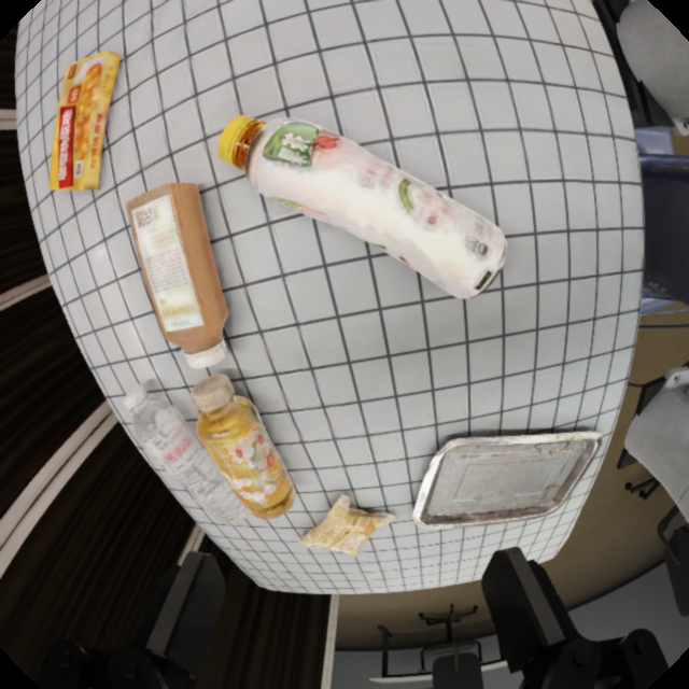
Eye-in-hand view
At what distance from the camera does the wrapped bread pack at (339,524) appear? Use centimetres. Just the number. 37.6
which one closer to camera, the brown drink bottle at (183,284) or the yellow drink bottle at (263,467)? brown drink bottle
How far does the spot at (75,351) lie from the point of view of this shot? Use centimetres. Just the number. 67.6
